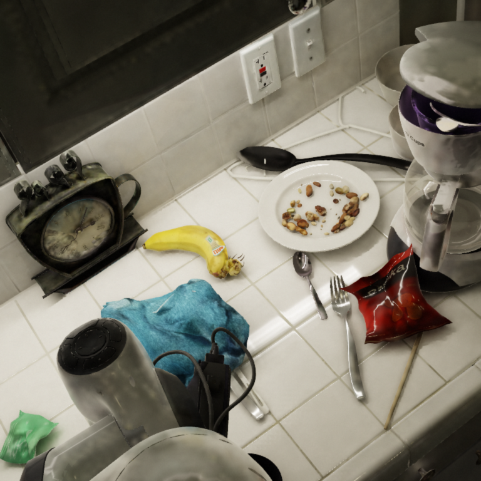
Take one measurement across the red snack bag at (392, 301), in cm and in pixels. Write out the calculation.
Physical size ≈ 11.3 cm
Opposite edges: (377, 271), (410, 336)
Size in the image = √((410 - 377)² + (336 - 271)²) = 73 px
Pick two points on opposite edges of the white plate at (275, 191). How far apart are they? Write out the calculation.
Physical size ≈ 20.7 cm
Opposite edges: (258, 206), (379, 206)
Size in the image = 379 - 258 = 121 px
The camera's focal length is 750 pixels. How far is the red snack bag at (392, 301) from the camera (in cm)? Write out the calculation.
Distance = focal length × physical size / size in the image = 750 × 11.3 / 73 = 116.1 cm
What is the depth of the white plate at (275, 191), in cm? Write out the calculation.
Distance = focal length × physical size / size in the image = 750 × 20.7 / 121 = 128.3 cm
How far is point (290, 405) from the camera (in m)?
1.089
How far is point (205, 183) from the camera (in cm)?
140.1
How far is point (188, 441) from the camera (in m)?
0.453
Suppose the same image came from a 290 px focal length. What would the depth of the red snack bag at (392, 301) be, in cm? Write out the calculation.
Distance = focal length × physical size / size in the image = 290 × 11.3 / 73 = 44.9 cm
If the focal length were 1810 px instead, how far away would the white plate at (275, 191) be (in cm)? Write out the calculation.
Distance = focal length × physical size / size in the image = 1810 × 20.7 / 121 = 309.6 cm
